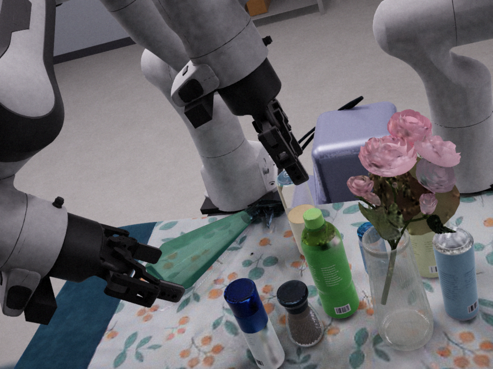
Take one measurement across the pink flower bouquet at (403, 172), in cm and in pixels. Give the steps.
Physical span ≈ 15.1 cm
Opposite edges: (375, 137), (451, 233)
Span in pixels = sqrt((451 - 375)^2 + (233 - 137)^2) = 122 px
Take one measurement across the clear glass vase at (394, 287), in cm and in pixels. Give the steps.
Physical span ≈ 7.5 cm
Opposite edges: (370, 291), (423, 283)
Span in pixels = sqrt((423 - 370)^2 + (291 - 283)^2) = 54 px
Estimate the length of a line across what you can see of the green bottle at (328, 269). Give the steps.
Physical span ≈ 6.1 cm
Opposite edges: (311, 275), (348, 263)
Span in pixels = sqrt((348 - 311)^2 + (275 - 263)^2) = 39 px
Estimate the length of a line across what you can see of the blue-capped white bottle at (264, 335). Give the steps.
Physical span ≈ 4.6 cm
Opposite edges: (247, 344), (274, 331)
Span in pixels = sqrt((274 - 247)^2 + (344 - 331)^2) = 30 px
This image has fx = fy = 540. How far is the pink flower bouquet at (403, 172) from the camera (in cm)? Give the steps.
Depth = focal length * physical span / span in pixels = 540 * 15.1 / 122 = 66.8 cm
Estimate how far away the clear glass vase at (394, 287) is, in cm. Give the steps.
Depth = focal length * physical span / span in pixels = 540 * 7.5 / 54 = 75.0 cm
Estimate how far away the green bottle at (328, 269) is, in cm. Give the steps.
Depth = focal length * physical span / span in pixels = 540 * 6.1 / 39 = 84.5 cm
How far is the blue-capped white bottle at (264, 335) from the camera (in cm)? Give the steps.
Depth = focal length * physical span / span in pixels = 540 * 4.6 / 30 = 82.8 cm
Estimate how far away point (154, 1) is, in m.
0.608
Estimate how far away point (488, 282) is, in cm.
86.8
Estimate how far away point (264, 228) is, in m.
1.156
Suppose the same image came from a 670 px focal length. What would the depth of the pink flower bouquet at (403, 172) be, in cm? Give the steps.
Depth = focal length * physical span / span in pixels = 670 * 15.1 / 122 = 82.9 cm
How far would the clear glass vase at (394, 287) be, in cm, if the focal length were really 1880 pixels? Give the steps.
Depth = focal length * physical span / span in pixels = 1880 * 7.5 / 54 = 261.1 cm
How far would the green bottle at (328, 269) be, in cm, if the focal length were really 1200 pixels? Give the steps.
Depth = focal length * physical span / span in pixels = 1200 * 6.1 / 39 = 187.7 cm
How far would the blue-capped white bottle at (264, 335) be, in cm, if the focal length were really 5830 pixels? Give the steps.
Depth = focal length * physical span / span in pixels = 5830 * 4.6 / 30 = 893.9 cm
